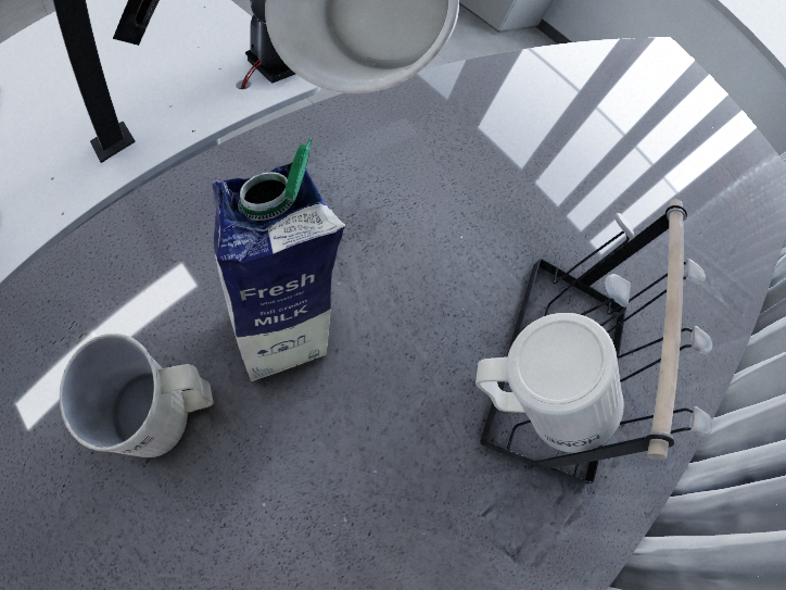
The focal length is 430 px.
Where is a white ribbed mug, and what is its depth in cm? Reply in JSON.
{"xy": [553, 375], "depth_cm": 27.6}
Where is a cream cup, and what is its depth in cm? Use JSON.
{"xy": [100, 372], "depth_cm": 25.6}
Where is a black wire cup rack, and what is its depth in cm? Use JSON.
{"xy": [672, 322], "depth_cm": 29.5}
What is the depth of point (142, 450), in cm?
25.3
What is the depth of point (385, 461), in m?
0.369
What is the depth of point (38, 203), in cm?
36.8
